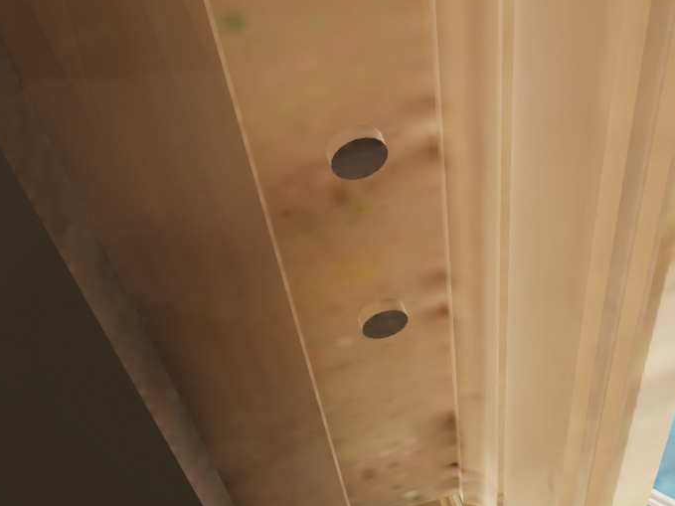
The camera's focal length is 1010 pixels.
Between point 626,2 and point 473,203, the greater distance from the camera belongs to point 473,203.
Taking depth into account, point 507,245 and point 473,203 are 1.3 centimeters apart.
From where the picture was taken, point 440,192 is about 24.1 centimeters away.
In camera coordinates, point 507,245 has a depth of 23.9 centimeters.
